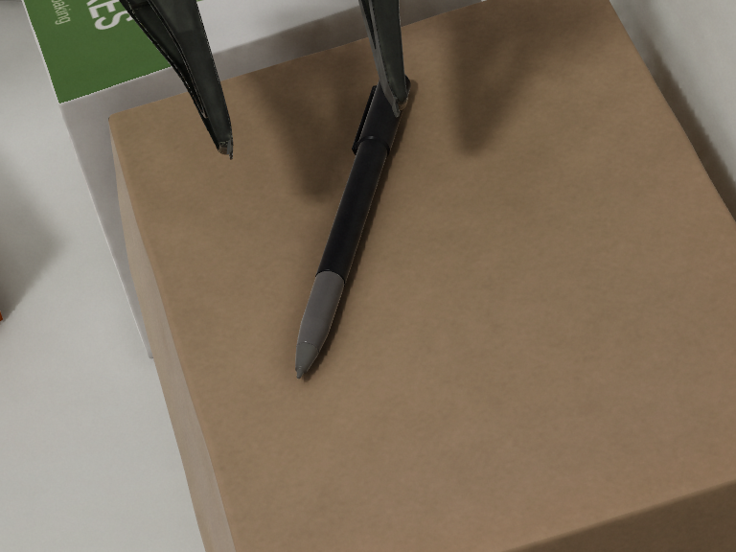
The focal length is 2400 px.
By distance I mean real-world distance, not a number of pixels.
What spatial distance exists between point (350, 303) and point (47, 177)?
346mm

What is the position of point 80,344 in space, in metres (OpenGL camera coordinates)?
(-0.117, -0.028, -0.982)

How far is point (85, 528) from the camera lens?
904mm

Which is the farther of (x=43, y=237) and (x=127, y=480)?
(x=43, y=237)

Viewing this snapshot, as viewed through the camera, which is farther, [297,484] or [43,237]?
[43,237]

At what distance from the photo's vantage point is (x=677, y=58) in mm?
836

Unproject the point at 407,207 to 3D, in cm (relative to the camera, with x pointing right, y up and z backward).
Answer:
(1.3, 2.2, -78.4)

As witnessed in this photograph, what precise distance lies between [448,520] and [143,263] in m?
0.18

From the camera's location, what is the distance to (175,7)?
2.411 feet

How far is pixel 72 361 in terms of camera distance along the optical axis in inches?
38.37

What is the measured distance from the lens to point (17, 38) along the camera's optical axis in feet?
3.78

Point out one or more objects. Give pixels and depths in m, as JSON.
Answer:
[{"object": "black pen", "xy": [368, 142], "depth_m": 0.799}]

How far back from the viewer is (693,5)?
0.79 meters

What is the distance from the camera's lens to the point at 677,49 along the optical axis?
2.727 ft

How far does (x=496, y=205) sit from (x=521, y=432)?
103mm

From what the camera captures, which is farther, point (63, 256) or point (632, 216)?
point (63, 256)

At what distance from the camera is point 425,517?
0.68 metres

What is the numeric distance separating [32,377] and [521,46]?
0.26 metres
